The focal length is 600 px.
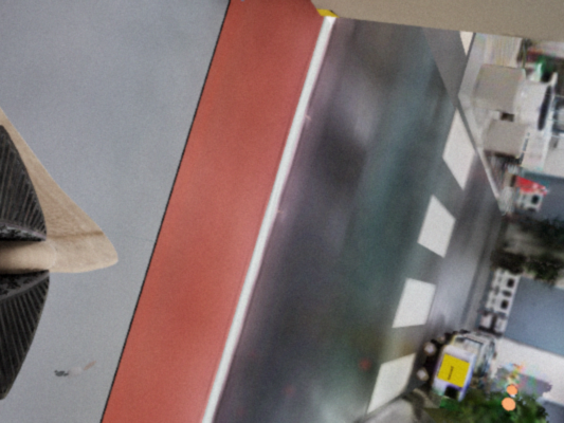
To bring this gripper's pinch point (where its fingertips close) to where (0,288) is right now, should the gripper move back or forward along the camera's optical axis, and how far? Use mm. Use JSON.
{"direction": "back", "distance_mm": 34}

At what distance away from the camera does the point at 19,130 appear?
153.6 cm

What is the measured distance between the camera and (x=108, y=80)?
1777 mm

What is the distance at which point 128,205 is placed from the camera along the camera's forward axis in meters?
2.005

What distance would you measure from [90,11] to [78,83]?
20.0 cm

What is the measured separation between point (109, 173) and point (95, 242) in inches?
66.93

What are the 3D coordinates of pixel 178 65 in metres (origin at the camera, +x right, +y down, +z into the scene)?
(-0.359, -0.504, 2.056)

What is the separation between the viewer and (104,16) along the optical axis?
169.9 cm

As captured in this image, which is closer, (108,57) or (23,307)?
(23,307)

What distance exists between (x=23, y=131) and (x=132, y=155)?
17.80 inches

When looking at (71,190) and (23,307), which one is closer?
(23,307)

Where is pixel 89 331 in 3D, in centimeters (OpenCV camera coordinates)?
(-64.5, 40.1, 198.6)

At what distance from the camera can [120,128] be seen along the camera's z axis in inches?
73.77

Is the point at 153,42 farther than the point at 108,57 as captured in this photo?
Yes

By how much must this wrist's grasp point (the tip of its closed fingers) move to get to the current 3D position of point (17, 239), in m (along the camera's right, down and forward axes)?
(-0.001, -0.006, -0.009)

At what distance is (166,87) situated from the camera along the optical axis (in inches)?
79.90

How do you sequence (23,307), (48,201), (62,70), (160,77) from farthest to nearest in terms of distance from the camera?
(160,77)
(62,70)
(48,201)
(23,307)

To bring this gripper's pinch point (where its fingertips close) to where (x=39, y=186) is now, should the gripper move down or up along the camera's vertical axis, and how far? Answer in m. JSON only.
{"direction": "up", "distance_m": 0.026}

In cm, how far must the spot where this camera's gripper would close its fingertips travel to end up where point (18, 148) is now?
9.5

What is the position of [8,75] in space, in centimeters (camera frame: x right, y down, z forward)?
(-67.8, -33.7, 146.7)

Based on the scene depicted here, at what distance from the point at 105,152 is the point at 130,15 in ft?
1.383

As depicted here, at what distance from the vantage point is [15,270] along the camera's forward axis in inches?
7.17

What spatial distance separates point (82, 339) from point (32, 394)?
0.742ft

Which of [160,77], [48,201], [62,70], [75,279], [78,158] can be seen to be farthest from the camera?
[160,77]

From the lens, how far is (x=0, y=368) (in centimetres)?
15.7

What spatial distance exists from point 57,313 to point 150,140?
0.639 metres

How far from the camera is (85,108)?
1.721m
